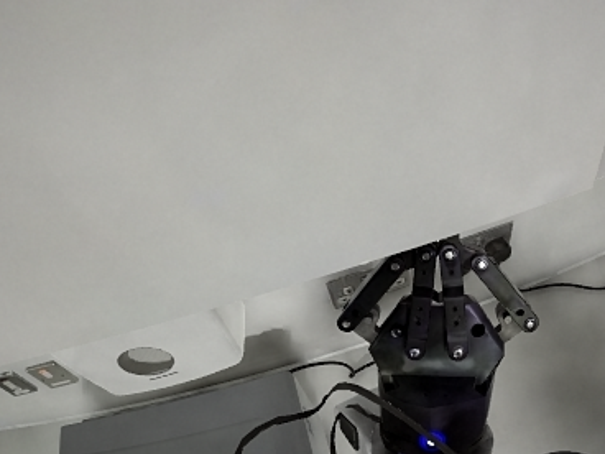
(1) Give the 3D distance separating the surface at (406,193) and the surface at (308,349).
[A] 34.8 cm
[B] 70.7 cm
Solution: B
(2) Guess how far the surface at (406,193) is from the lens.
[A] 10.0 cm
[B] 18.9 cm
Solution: B
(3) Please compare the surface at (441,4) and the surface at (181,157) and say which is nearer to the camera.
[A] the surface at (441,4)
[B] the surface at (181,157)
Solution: A
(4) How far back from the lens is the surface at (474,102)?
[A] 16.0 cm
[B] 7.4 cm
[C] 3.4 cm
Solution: A
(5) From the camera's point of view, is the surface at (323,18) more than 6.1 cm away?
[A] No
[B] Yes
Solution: B
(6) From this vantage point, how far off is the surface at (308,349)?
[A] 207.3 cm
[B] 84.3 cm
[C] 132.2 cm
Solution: B
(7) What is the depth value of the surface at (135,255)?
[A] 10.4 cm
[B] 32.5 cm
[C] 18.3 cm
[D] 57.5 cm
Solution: C
